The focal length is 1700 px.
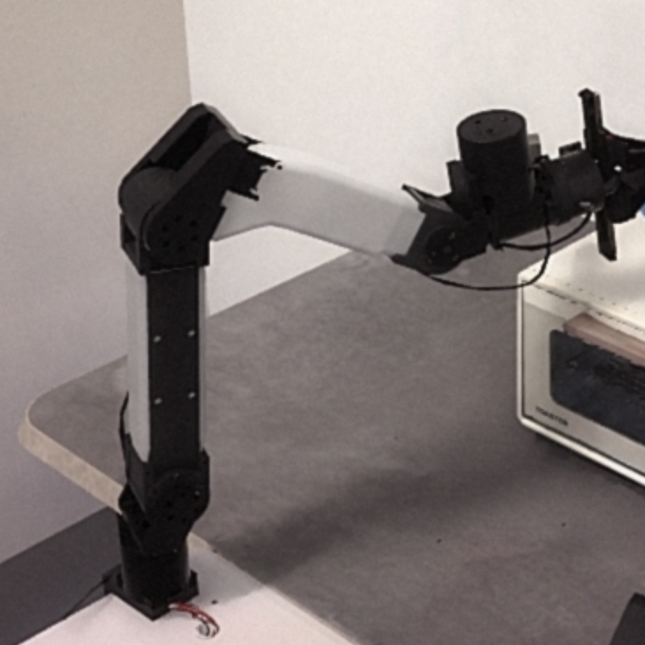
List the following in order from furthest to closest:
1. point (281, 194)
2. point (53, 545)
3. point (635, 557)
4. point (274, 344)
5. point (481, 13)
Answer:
point (53, 545) → point (481, 13) → point (274, 344) → point (635, 557) → point (281, 194)

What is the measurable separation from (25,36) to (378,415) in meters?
1.002

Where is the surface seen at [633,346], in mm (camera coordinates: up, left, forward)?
(-22, -287, 1564)

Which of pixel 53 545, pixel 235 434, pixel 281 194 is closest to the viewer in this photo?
pixel 281 194

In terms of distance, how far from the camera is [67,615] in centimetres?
152.7

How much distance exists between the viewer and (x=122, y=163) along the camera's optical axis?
273.1 centimetres

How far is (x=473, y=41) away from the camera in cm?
223.8

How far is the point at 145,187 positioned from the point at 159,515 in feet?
0.970

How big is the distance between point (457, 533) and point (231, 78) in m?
1.221

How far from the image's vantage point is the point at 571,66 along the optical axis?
2122 mm

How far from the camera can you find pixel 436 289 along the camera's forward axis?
2.056 meters

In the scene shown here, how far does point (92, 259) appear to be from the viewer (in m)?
2.761

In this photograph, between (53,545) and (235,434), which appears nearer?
(235,434)

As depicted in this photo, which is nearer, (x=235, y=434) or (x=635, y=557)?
(x=635, y=557)

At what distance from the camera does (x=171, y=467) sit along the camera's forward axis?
1488 mm

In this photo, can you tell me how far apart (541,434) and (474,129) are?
40.0 centimetres

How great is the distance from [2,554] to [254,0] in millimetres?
1014

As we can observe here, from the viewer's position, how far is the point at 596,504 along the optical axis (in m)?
1.671

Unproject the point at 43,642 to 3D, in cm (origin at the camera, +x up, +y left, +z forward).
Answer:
(-28.2, 24.6, 152.3)

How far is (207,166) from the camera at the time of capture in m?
1.345

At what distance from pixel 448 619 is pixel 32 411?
564 millimetres

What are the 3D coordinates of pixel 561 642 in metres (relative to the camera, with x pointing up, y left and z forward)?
(-0.280, -0.210, 1.502)

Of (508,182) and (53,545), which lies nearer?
(508,182)
